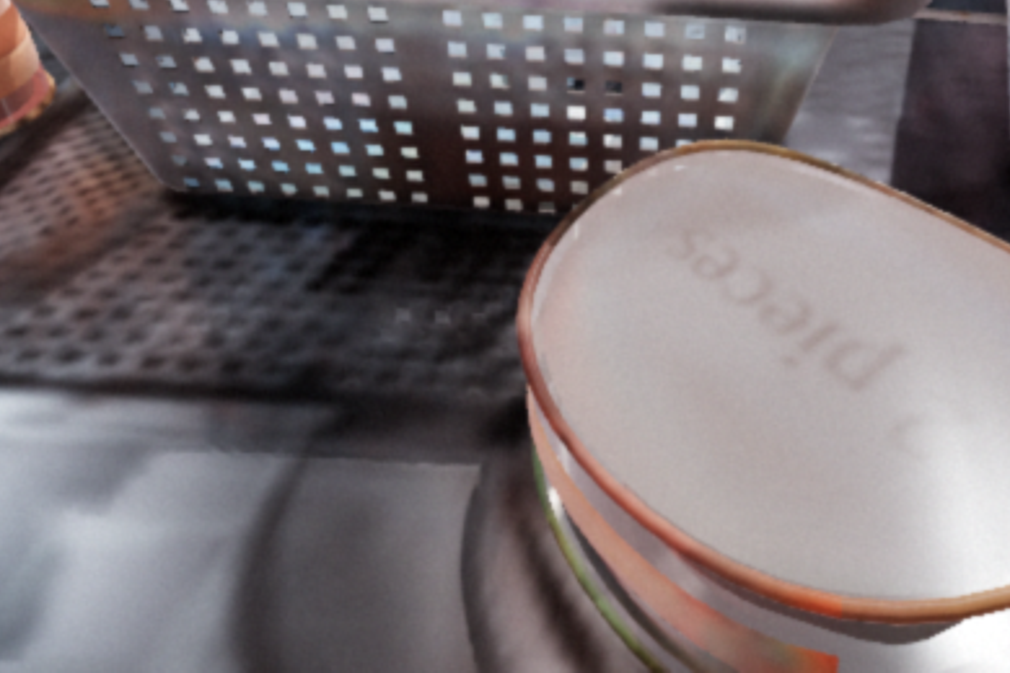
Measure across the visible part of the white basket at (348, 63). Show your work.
Real span ≈ 25.4 cm
Edges: (36, 31), (835, 31)
Apparent span = 835 - 36 = 799 px
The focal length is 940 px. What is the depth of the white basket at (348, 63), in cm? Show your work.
Depth = focal length · real span / apparent span = 940 · 25.4 / 799 = 29.9 cm
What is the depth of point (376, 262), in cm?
34.1
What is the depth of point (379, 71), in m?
0.309
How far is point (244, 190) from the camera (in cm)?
35.8
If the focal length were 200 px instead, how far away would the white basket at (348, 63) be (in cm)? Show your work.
Depth = focal length · real span / apparent span = 200 · 25.4 / 799 = 6.4 cm
